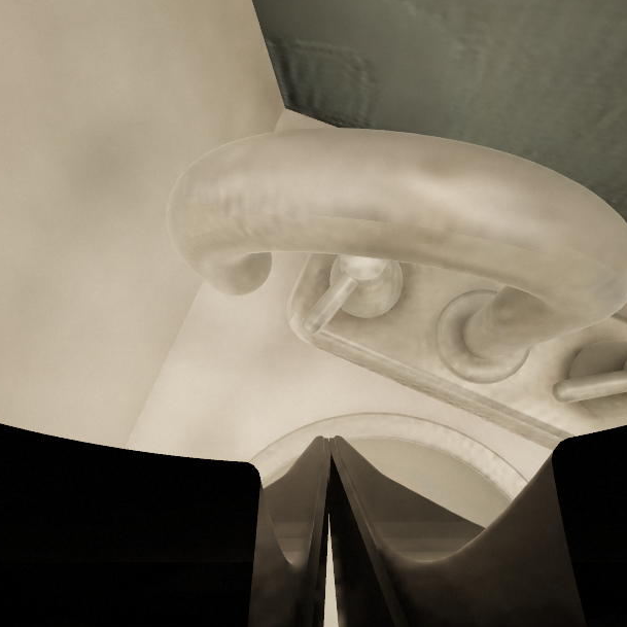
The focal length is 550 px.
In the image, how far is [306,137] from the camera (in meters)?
0.082

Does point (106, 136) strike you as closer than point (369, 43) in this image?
Yes

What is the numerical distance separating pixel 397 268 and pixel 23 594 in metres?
0.180

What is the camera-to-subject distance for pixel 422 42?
17.4 centimetres

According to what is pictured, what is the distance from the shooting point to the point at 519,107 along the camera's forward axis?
18.4 cm

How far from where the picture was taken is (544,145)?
19.9 centimetres

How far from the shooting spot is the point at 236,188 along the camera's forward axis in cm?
8.5

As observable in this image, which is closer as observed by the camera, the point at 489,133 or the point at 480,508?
the point at 489,133

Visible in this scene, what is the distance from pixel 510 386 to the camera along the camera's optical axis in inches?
8.43

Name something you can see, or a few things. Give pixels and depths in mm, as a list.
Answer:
- spout [534, 232]: 78 mm
- tap handle [607, 374]: 172 mm

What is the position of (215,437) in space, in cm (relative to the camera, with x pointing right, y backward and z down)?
(-4.2, -23.9, 5.3)

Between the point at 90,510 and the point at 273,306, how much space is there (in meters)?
0.224

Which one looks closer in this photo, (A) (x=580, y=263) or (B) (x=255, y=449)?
(A) (x=580, y=263)

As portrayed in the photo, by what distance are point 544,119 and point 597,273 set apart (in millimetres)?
118

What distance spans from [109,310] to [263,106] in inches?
4.35

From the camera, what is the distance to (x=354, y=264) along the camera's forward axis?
183 millimetres

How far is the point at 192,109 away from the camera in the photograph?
0.598ft

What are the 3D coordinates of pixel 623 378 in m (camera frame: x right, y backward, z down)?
(0.095, -0.170, 0.020)
